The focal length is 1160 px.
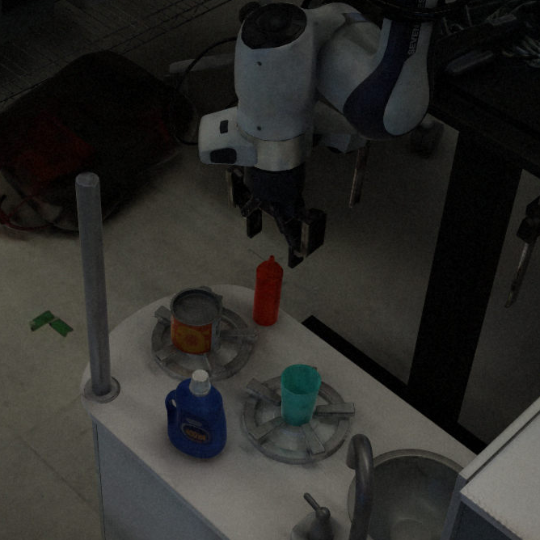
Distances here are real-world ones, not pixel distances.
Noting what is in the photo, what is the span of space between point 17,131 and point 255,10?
1.148m

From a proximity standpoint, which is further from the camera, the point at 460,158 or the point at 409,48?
the point at 460,158

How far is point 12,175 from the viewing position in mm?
2253

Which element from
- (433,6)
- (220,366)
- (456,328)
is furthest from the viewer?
(456,328)

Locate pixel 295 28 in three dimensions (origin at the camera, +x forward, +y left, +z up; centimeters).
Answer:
(120.3, -2.6, 25.0)

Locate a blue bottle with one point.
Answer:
[187,423]

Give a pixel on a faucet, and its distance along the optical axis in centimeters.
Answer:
[362,455], 120.9 centimeters

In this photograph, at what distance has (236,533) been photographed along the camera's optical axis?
1325 millimetres

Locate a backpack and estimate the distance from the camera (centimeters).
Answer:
[106, 95], 235.8 centimeters

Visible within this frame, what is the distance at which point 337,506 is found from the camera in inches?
53.48

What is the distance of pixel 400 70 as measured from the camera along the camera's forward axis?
1195 millimetres

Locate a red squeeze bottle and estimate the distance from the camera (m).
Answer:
[263,293], 1.510 m

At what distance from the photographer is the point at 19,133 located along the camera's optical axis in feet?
7.454

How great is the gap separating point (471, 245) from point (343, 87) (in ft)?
1.398

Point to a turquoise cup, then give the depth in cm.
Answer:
(297,390), 143.2 cm

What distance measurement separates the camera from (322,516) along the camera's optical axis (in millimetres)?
1271

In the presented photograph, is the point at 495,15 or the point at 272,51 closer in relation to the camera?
the point at 272,51

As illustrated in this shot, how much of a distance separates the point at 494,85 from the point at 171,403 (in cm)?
55.1

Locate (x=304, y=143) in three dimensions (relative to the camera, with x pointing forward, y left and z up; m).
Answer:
(1.304, -0.039, 0.142)

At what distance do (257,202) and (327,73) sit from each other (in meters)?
0.218

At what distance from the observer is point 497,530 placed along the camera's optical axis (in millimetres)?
955

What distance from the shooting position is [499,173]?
147.8 cm
